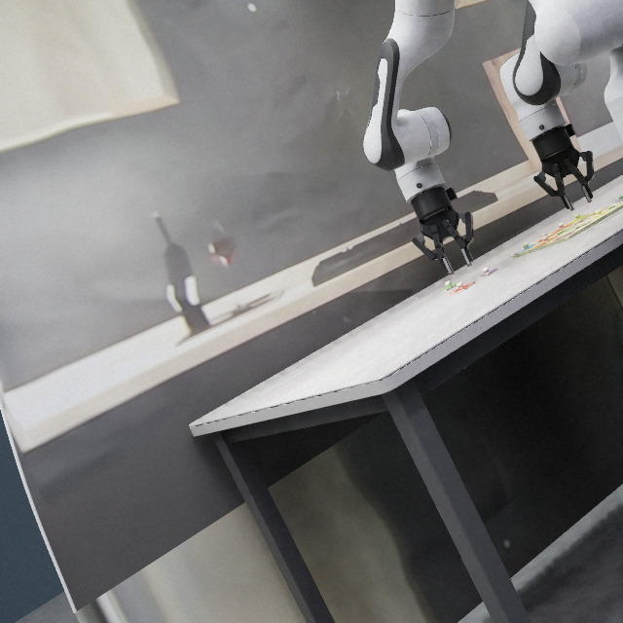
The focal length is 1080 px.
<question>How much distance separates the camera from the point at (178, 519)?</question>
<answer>7.0 ft</answer>
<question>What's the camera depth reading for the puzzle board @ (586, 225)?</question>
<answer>7.0 ft</answer>
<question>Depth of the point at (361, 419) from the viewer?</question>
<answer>7.9 ft</answer>
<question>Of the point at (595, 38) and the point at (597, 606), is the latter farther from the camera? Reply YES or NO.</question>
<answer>YES</answer>
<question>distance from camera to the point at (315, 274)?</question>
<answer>7.9 ft</answer>
